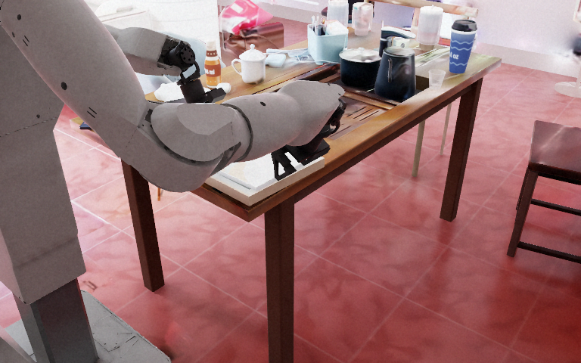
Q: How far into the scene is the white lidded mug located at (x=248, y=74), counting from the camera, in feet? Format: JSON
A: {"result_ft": 6.2}
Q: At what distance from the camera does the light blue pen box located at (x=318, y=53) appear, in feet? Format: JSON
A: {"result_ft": 6.8}
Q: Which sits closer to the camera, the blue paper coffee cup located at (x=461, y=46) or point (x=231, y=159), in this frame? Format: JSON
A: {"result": "point (x=231, y=159)"}
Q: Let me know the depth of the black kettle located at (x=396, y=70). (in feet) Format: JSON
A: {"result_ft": 6.1}
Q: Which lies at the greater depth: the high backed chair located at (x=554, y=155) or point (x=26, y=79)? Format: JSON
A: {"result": "high backed chair located at (x=554, y=155)"}
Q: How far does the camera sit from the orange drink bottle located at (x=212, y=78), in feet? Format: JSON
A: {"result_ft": 6.1}
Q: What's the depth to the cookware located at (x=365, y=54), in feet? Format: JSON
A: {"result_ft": 6.6}
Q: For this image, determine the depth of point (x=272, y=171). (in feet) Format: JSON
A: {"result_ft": 4.1}
